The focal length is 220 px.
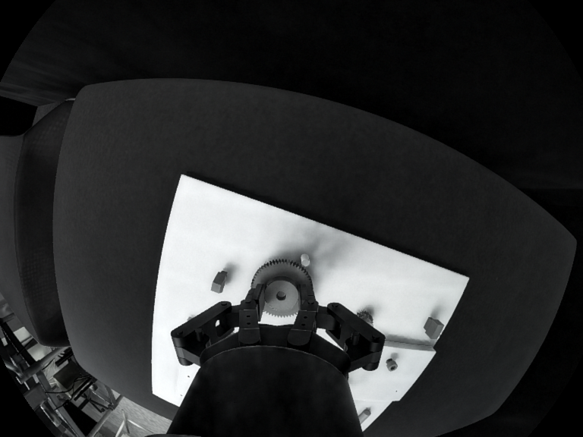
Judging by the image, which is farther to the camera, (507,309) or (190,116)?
(507,309)

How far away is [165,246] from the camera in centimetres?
22.3

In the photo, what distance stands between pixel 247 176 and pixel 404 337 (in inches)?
10.97

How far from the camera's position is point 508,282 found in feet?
0.773

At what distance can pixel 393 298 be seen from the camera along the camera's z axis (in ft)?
0.749

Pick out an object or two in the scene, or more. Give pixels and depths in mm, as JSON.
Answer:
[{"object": "large gray gear", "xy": [273, 276], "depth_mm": 210}]

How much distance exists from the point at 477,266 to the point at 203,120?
403mm

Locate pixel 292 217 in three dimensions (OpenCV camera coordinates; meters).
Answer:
(0.001, -0.001, 0.219)

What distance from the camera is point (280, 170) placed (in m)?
0.221

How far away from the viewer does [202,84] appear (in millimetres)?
211

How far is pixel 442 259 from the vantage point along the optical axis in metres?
0.231

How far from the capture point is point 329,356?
101 mm

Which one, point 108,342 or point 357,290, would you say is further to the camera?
point 108,342

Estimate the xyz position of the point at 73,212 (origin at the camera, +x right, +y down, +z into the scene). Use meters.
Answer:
(-0.341, -0.009, 0.227)

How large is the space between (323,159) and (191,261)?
0.588 feet

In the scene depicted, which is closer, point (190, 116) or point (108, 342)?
point (190, 116)

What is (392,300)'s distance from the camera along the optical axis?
229 mm

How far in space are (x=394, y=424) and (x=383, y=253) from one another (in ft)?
1.251
